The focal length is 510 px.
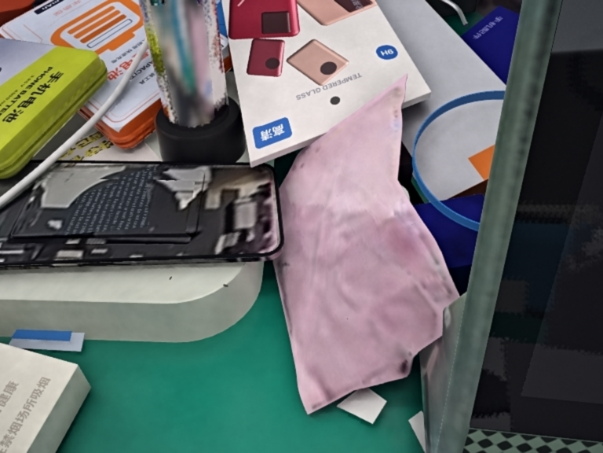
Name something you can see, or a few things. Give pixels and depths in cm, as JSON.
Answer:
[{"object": "white cable", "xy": [74, 138], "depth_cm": 24.7}, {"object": "pink cloth", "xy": [336, 297], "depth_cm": 18.6}]

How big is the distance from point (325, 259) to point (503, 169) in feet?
0.342

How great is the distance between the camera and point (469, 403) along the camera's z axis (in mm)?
127

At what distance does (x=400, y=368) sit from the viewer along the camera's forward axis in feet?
0.578

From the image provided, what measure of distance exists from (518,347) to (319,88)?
16.8cm

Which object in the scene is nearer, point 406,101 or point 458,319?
point 458,319

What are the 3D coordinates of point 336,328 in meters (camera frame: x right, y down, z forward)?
(0.013, 0.037, 0.188)

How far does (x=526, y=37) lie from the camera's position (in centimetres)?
9.5

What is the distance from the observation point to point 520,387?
123 millimetres

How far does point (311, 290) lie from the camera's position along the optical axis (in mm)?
206

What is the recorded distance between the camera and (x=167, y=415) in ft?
0.614

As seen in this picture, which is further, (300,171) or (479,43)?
(479,43)

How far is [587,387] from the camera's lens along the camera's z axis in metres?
0.121

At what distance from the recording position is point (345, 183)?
204 millimetres

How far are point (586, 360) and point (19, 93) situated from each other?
0.875ft

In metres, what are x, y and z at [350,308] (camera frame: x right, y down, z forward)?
(0.017, 0.029, 0.182)

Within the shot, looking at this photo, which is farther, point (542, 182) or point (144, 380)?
point (144, 380)

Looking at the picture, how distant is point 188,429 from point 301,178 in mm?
115
